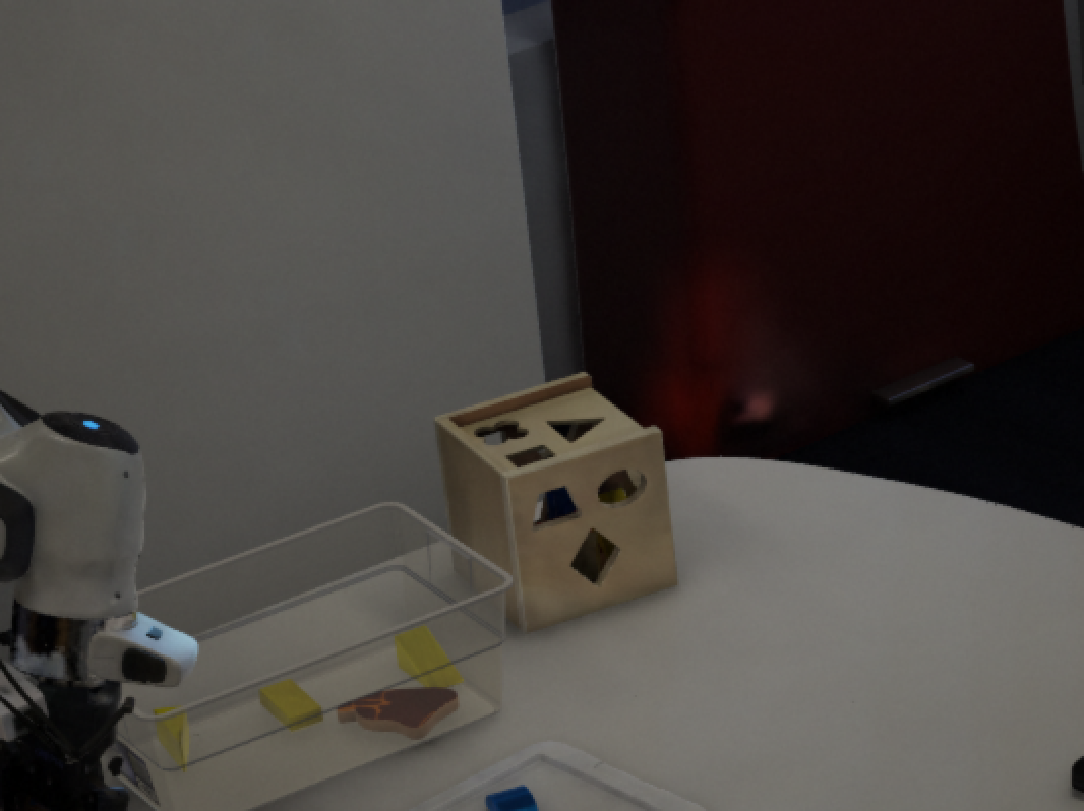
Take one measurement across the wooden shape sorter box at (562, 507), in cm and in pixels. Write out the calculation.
True size ~ 19.9 cm
Edge pixels: (526, 388), (594, 611)
Size in the image = sqrt((594 - 526)**2 + (611 - 388)**2) = 233 px
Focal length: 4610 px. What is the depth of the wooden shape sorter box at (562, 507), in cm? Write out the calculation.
Depth = focal length * true size / size in the image = 4610 * 19.9 / 233 = 393.7 cm
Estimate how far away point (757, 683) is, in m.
3.605
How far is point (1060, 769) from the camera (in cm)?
343.0
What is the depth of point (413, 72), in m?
5.050
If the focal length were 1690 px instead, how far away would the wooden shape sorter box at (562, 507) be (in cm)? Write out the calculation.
Depth = focal length * true size / size in the image = 1690 * 19.9 / 233 = 144.3 cm
